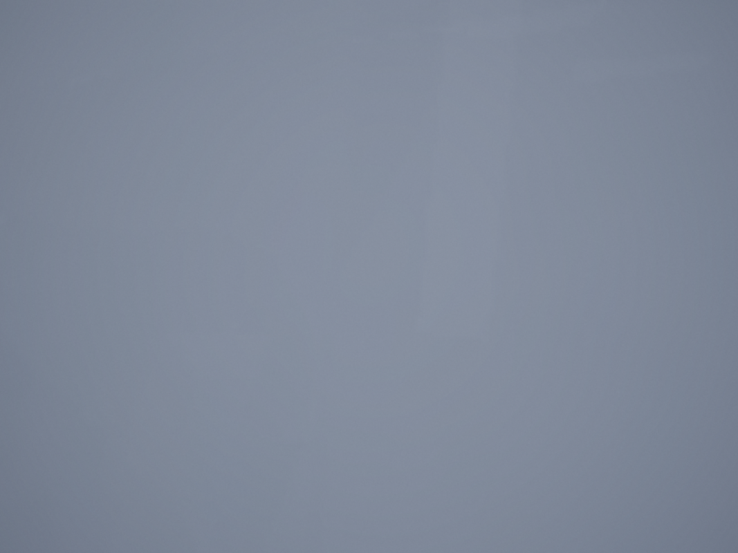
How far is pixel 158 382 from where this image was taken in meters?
0.410

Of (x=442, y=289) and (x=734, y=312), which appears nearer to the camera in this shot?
(x=734, y=312)

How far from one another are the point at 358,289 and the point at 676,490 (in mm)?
57

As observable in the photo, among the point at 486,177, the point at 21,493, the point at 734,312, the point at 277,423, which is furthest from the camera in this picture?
the point at 21,493

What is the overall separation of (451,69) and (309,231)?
0.031 metres

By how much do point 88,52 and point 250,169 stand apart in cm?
3.8

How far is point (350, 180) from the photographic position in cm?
38.4

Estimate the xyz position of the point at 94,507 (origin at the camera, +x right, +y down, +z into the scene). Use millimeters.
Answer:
(-37, 31, 419)

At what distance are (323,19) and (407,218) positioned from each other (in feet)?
0.098

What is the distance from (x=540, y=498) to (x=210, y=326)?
0.062 meters

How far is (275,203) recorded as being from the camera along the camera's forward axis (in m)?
0.394

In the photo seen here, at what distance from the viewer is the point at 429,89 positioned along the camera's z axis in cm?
37.4

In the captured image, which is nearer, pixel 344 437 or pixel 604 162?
pixel 604 162

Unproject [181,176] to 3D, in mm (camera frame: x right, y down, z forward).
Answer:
(-25, -13, 407)

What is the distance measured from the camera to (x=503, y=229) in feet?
1.197

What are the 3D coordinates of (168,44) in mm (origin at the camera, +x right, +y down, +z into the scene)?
(-27, -31, 410)

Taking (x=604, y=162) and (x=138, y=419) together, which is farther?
(x=138, y=419)

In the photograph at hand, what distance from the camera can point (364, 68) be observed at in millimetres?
383

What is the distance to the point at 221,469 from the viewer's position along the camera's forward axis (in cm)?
40.0

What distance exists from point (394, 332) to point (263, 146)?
3.4 centimetres

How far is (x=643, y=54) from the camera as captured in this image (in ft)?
1.147

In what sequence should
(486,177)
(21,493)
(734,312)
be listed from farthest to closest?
(21,493) > (486,177) > (734,312)

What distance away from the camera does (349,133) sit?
384mm
